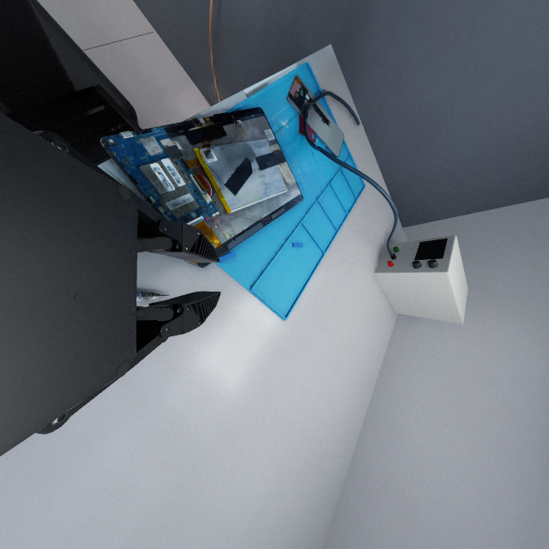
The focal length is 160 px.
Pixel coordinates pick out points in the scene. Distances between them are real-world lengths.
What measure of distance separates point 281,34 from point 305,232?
2.914 ft

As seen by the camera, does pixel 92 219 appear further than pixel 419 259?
No

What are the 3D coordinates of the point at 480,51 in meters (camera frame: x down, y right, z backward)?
(-0.619, 0.571, -0.441)

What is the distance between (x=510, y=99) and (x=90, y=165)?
0.991 metres

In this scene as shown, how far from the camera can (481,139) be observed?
548mm

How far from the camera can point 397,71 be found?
53.8 cm

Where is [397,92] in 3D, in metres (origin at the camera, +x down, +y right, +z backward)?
(-0.652, 0.440, -0.570)

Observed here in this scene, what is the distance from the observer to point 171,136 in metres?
0.197

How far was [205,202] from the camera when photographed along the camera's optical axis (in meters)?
0.216

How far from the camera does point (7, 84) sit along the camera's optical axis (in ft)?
1.246

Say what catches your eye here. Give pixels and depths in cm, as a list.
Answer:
- silicone work mat [285,270]: 30.2 cm
- thick dark cable [325,93]: 34.7 cm
- opened tablet [159,174]: 18.8 cm

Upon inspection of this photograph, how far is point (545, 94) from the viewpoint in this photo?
0.438m

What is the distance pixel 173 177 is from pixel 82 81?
816mm

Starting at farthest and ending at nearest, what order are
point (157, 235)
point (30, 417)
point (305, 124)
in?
point (305, 124)
point (157, 235)
point (30, 417)

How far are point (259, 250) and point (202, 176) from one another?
0.424 feet

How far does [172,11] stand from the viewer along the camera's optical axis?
74.4 cm

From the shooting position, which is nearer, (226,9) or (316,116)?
(316,116)

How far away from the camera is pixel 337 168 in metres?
0.391
